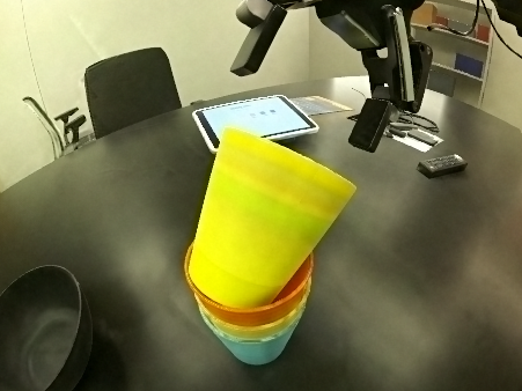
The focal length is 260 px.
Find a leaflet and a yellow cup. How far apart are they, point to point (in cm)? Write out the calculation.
Leaflet: pixel (329, 105), depth: about 81.0 cm
Yellow cup: pixel (262, 228), depth: about 11.0 cm
Gap across the image: about 51.8 cm
Depth gap = 81.0 - 11.0 = 70.0 cm
Distance = sqrt(gap across the image^2 + depth gap^2) = sqrt(51.8^2 + 70.0^2) = 87.1 cm
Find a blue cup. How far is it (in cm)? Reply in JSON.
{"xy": [258, 353], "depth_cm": 17.6}
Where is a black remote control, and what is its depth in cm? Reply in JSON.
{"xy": [448, 168], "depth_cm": 44.7}
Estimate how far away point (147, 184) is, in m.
0.467
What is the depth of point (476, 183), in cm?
43.9
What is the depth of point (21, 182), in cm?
58.5
